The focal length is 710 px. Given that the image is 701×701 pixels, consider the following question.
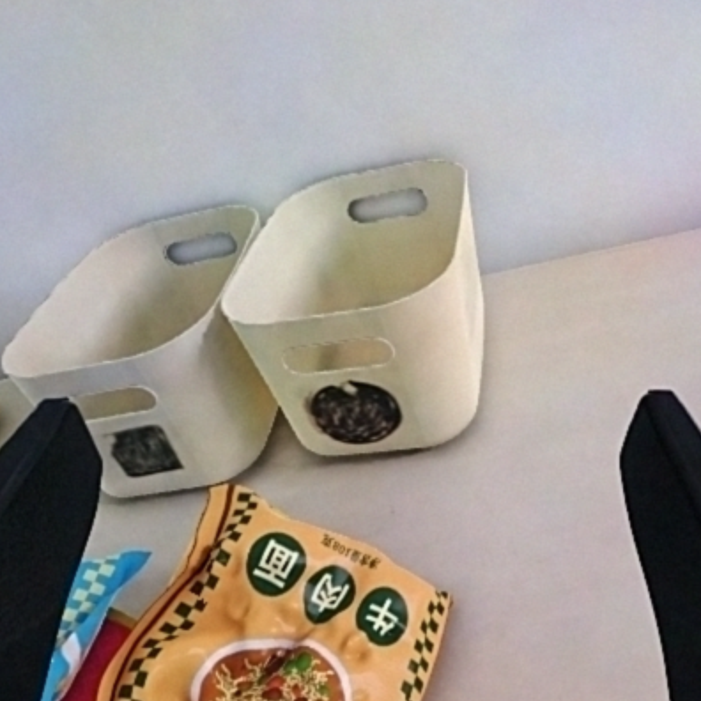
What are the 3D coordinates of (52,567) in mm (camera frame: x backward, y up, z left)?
(-122, -34, 48)

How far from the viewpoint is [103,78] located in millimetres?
640

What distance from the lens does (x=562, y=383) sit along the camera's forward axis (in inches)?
22.13

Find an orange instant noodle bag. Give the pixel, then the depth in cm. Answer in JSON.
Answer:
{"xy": [300, 620], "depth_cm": 38.4}

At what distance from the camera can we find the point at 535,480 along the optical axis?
49.3 centimetres

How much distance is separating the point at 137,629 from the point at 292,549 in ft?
0.272

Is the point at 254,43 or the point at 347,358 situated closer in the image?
the point at 254,43

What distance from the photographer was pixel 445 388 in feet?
1.681

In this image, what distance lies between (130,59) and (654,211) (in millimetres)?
511

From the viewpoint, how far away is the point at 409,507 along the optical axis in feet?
1.674

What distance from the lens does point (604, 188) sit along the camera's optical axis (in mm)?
663

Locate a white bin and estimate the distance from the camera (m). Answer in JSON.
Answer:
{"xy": [354, 383], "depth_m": 0.509}

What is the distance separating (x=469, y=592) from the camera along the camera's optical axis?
0.441m

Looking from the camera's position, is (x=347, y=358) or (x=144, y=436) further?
(x=347, y=358)

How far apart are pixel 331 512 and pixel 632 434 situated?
42.4cm

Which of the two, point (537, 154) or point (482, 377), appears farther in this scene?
point (537, 154)

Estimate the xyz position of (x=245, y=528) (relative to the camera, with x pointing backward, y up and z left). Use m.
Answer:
(-0.398, -0.095, 0.056)

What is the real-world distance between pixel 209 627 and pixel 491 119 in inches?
18.83

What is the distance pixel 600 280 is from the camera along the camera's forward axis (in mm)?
658
